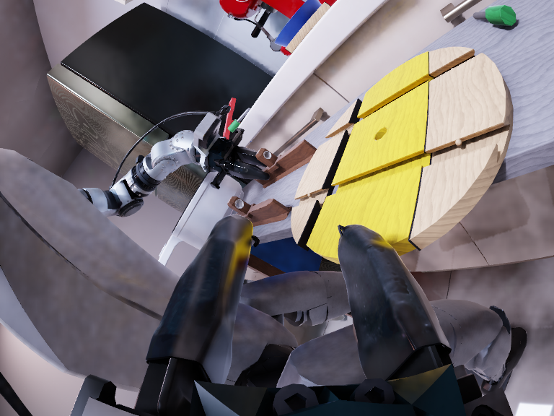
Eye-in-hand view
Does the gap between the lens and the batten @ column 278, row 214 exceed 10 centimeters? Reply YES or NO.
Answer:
YES
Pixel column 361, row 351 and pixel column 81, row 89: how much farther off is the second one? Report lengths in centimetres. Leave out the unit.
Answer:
49.4
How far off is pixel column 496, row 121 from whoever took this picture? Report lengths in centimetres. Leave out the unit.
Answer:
7.9
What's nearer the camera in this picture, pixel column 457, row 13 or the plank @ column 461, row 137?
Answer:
plank @ column 461, row 137
